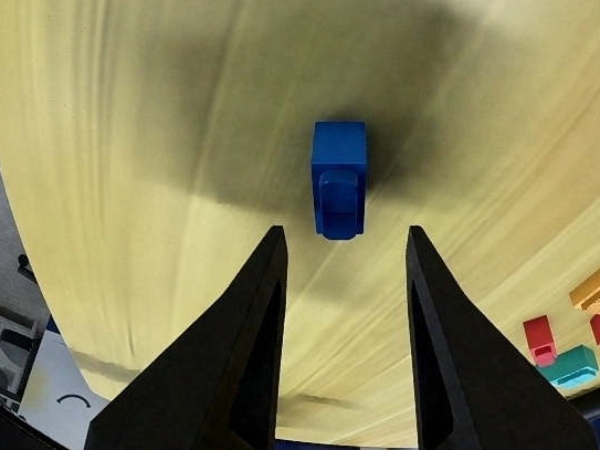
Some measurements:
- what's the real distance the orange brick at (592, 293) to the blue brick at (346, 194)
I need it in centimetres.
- Approx. 16.2 cm.
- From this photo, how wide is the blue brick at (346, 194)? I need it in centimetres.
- Approx. 1.5 cm.
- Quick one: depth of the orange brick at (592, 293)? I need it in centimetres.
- Approx. 19.1 cm.
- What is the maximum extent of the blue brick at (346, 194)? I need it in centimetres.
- Approx. 3.6 cm.
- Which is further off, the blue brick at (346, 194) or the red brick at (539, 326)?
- The red brick.
